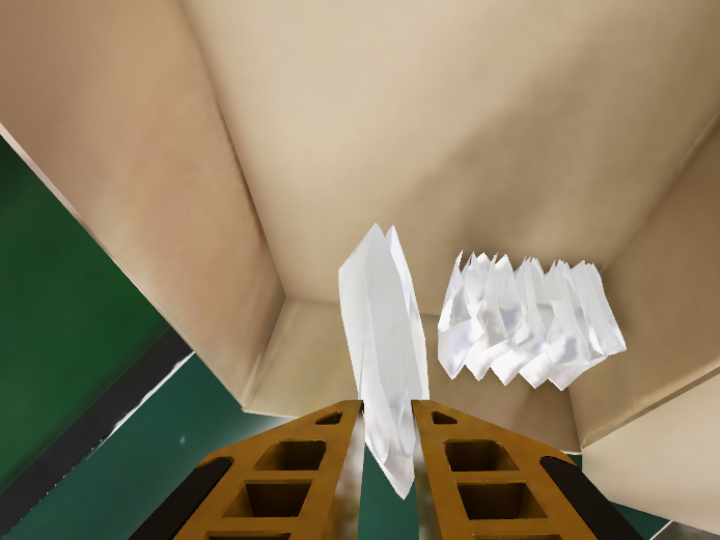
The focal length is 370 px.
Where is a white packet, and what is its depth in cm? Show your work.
Position in the image: (383, 282)
Edge pixels: (366, 235), (412, 482)
Apparent span = √((412 − 366)² + (482 − 235)²) = 251 px
Actual span ≈ 7.7 cm
Depth = focal length × actual span ÷ apparent span = 370 × 7.7 ÷ 251 = 11.4 cm
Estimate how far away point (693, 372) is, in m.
0.175
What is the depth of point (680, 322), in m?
0.186
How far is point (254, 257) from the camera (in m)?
0.271
